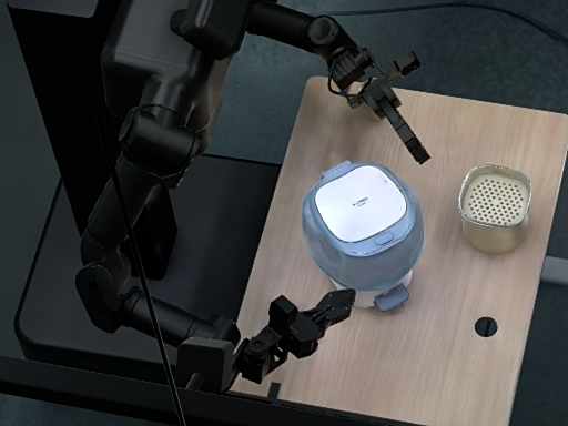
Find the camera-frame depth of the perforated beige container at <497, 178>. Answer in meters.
4.70 m.
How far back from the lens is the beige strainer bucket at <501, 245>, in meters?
4.68 m.
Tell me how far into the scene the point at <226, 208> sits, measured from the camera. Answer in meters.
5.25 m.
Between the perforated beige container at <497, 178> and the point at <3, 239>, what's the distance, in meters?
1.49 m.
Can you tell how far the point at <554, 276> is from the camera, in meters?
5.40 m.
